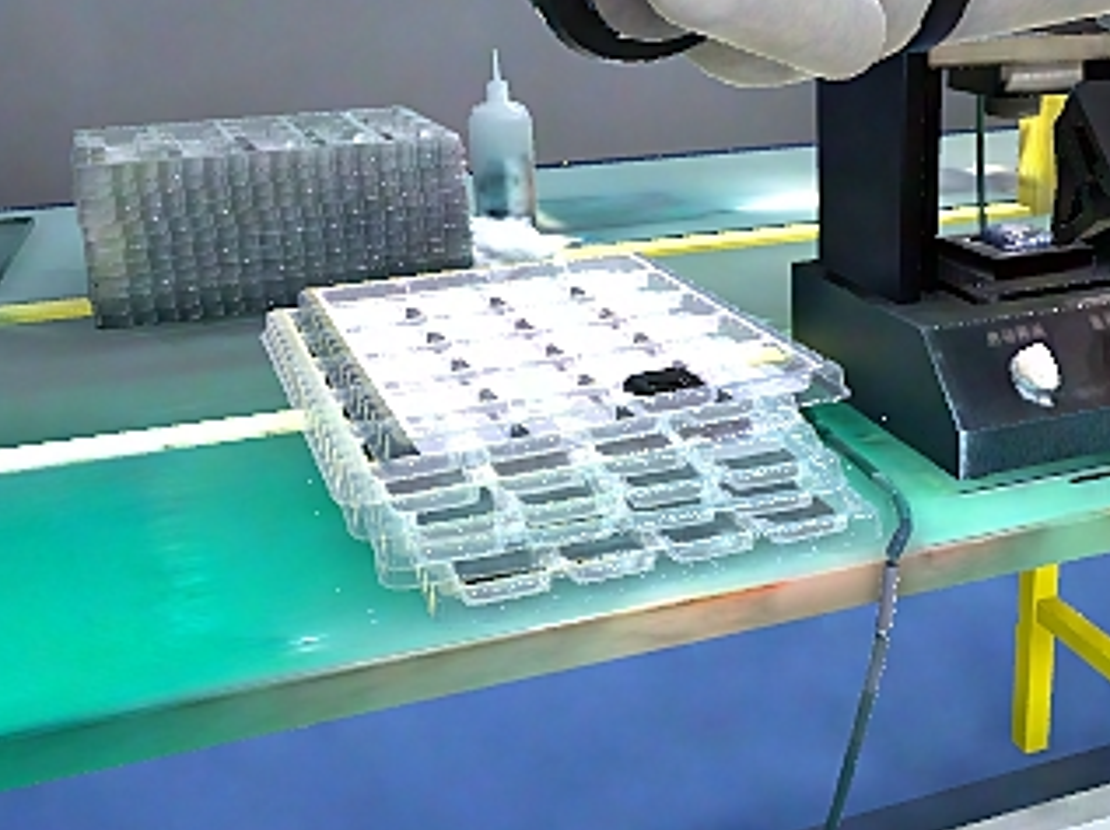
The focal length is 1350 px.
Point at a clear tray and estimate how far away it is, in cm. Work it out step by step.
Location: (579, 323)
Opposite edges: (333, 387), (763, 325)
Size in the image = √((763 - 333)² + (387 - 325)²) = 434 px
Physical size ≈ 24.8 cm
Depth = focal length · physical size / size in the image = 1350 · 24.8 / 434 = 77.1 cm
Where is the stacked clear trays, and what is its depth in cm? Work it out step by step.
Location: (807, 495)
Opposite edges: (378, 569), (847, 484)
Size in the image = √((847 - 378)² + (569 - 484)²) = 477 px
Physical size ≈ 24.7 cm
Depth = focal length · physical size / size in the image = 1350 · 24.7 / 477 = 69.9 cm
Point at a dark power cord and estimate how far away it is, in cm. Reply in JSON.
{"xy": [908, 523], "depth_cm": 72.8}
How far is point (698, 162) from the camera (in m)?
1.883
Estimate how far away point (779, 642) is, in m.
2.088
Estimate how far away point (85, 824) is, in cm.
169.1
